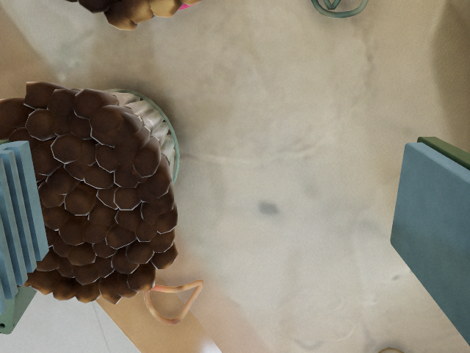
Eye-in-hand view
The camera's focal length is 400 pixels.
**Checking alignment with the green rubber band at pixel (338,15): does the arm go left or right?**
right

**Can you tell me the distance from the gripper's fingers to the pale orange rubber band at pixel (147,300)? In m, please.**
0.131

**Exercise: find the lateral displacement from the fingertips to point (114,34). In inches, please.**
left 1.5

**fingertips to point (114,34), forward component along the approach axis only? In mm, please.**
87

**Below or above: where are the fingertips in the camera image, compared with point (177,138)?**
below

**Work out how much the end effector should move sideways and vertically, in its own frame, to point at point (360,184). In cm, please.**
right 6.3, down 3.5

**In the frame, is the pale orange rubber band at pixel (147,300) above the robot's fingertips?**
no

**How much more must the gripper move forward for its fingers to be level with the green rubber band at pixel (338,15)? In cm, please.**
8.0

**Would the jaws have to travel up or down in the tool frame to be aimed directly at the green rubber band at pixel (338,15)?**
up

